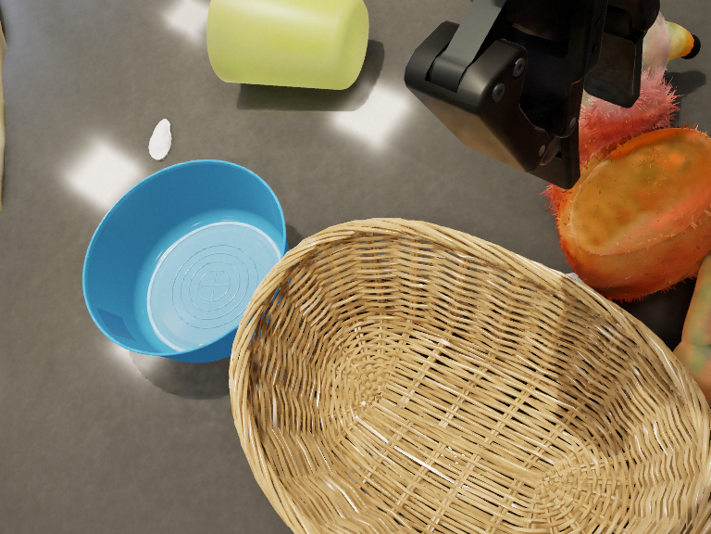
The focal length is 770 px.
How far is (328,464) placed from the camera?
1.272 ft

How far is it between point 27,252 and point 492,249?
0.316 metres

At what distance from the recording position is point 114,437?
0.433 metres

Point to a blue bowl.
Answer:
(159,259)

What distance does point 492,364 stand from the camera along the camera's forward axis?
39.7 centimetres

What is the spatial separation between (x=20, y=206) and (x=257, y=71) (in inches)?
7.56

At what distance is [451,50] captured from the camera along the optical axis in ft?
0.694

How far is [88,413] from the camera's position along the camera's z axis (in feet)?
1.457

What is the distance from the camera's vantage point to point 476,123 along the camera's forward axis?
0.712 feet

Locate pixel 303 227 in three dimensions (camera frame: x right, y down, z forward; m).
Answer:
(-0.031, -0.024, 0.464)

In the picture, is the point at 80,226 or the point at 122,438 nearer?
the point at 122,438

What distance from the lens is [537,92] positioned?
252 mm

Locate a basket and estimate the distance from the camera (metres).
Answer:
[321,492], 0.354 metres

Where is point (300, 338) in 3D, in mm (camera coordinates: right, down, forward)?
(-29, 38, 405)

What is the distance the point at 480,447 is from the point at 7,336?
0.985ft

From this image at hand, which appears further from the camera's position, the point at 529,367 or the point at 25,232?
the point at 25,232

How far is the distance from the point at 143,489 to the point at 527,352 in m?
0.215

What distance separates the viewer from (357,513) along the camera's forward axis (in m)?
0.362

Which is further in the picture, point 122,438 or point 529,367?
point 122,438
